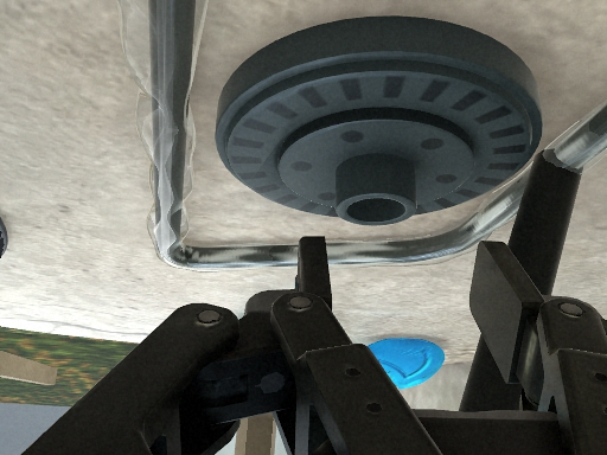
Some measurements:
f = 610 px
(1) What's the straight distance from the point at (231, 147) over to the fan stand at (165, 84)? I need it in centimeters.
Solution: about 3.9 cm
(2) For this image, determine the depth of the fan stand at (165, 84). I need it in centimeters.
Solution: about 19.2 cm
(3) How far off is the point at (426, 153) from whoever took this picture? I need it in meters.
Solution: about 0.216 m
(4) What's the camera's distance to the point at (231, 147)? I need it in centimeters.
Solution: about 22.4 cm
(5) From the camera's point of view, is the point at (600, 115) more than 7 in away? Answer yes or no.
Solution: yes
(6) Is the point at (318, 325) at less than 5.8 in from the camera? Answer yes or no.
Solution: yes
